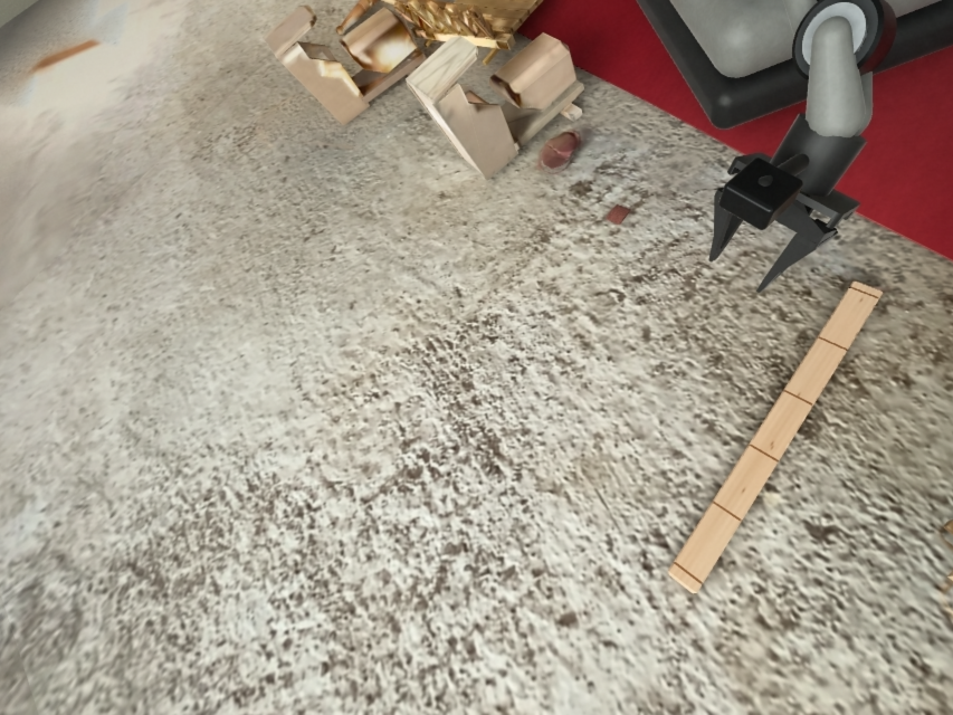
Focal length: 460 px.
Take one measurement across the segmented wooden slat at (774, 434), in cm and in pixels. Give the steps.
Physical span ~ 41.9 cm
Opposite edges: (681, 584), (868, 285)
Span in pixels = sqrt((868 - 681)**2 + (584 - 285)**2) = 353 px
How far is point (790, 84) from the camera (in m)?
0.64
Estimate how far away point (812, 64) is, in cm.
33.7
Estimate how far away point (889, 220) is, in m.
0.61
